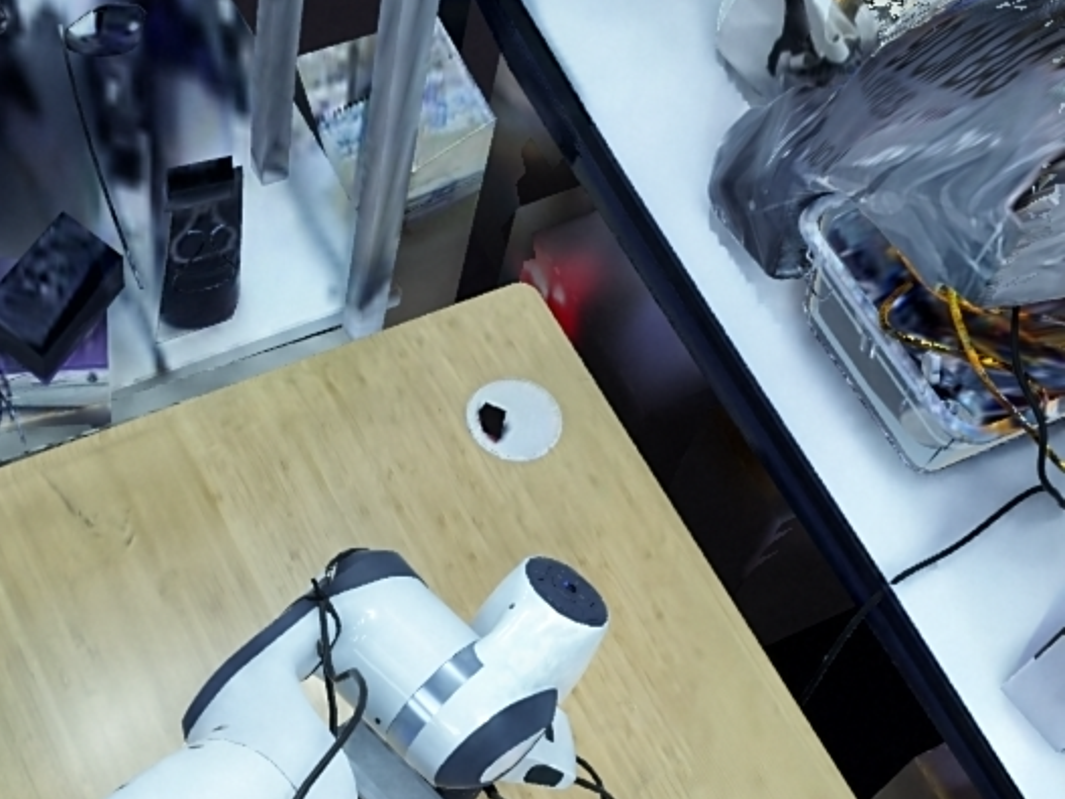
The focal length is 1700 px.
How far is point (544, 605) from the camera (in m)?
1.145
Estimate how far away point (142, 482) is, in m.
1.562
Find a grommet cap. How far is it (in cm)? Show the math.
Position in the image: (522, 407)
Opposite edges: (469, 417), (559, 417)
Size in pixels = 559 - 469 = 90 px
Physical size: about 8.8 cm
Depth = focal length * physical size / size in pixels = 1700 * 8.8 / 90 = 166.2 cm
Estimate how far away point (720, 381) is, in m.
1.724
